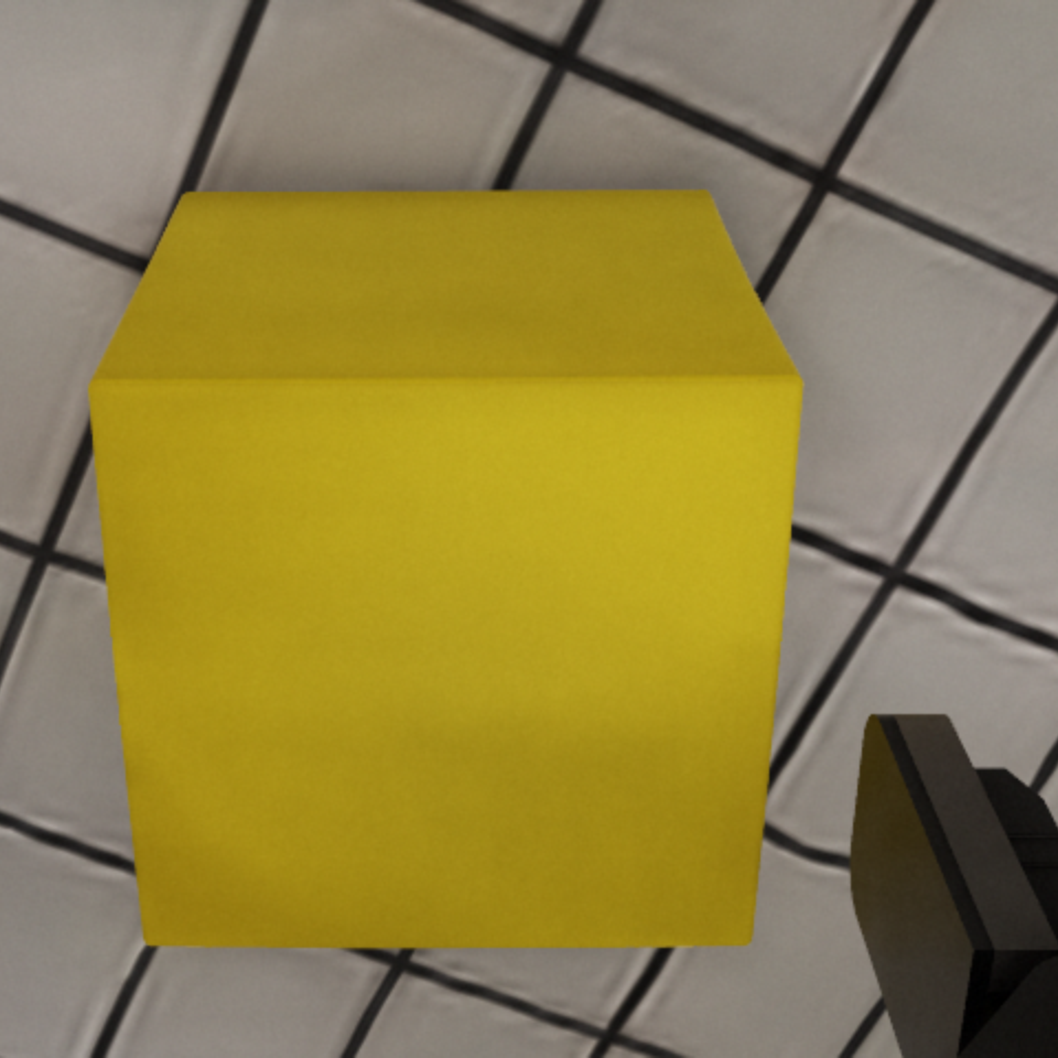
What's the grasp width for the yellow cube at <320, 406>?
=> Around 7.0 centimetres
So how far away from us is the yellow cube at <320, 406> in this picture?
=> Around 17.4 centimetres
